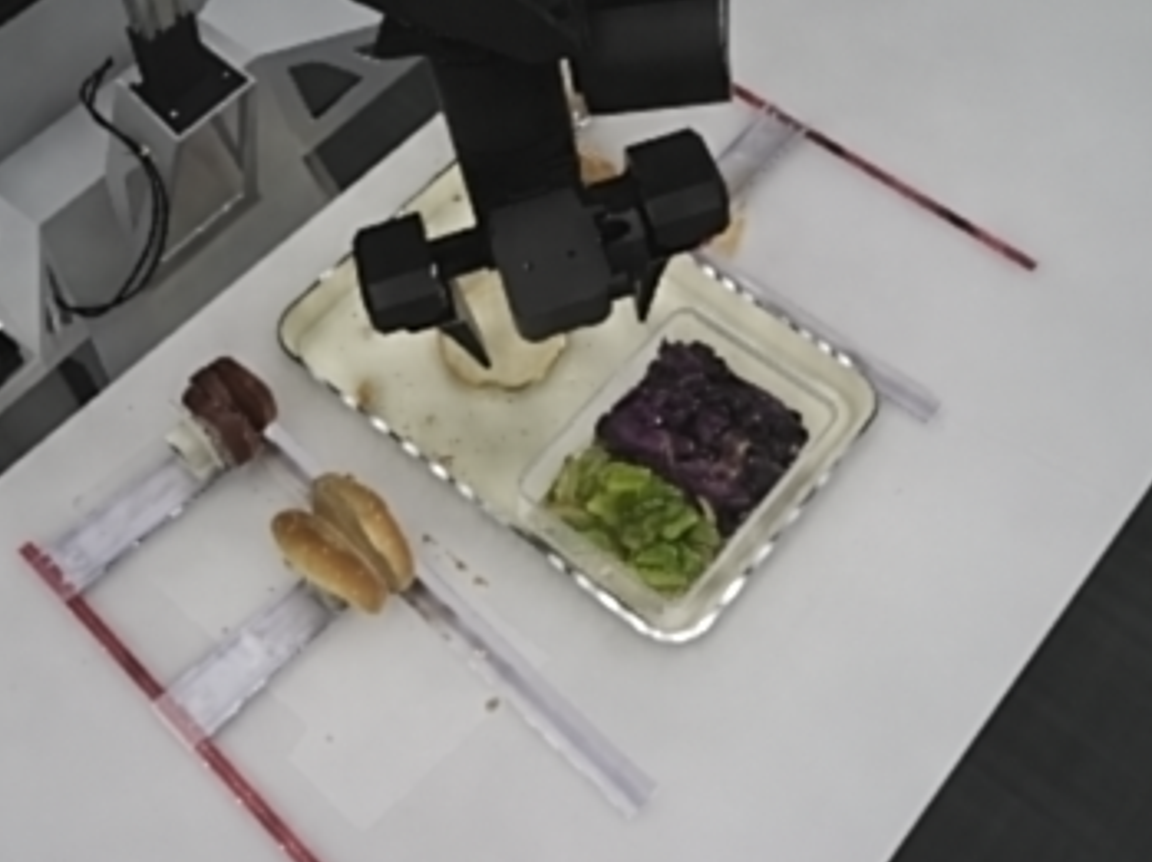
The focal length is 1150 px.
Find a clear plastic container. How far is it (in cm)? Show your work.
Pixel: (816, 394)
Endpoints: (579, 567), (761, 347)
Span in the image = sqrt((761 - 579)^2 + (567 - 347)^2) = 286 px
Actual span ≈ 19.8 cm
Depth = focal length * actual span / span in the image = 1150 * 19.8 / 286 = 79.6 cm
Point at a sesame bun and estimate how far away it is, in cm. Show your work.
Pixel: (305, 530)
Endpoints: (279, 512), (380, 613)
Span in the image = sqrt((380 - 279)^2 + (613 - 512)^2) = 143 px
Actual span ≈ 8.8 cm
Depth = focal length * actual span / span in the image = 1150 * 8.8 / 143 = 70.8 cm
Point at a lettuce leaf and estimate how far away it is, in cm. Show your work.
Pixel: (645, 513)
Endpoints: (603, 472), (675, 538)
Span in the image = sqrt((675 - 603)^2 + (538 - 472)^2) = 98 px
Actual span ≈ 6.2 cm
Depth = focal length * actual span / span in the image = 1150 * 6.2 / 98 = 72.8 cm
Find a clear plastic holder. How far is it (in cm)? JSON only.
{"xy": [196, 701], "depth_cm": 71.7}
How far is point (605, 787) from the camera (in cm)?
70.0
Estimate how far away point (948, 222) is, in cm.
90.0
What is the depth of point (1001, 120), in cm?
94.8
